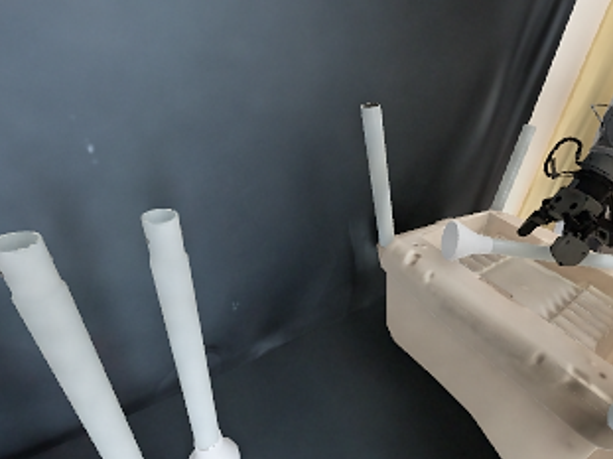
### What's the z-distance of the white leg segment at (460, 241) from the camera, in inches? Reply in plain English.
18.4 in, roughly.

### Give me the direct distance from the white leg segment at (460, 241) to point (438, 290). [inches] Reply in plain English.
They're about 3.3 in apart.

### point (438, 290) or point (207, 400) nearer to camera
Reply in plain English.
Looks like point (207, 400).

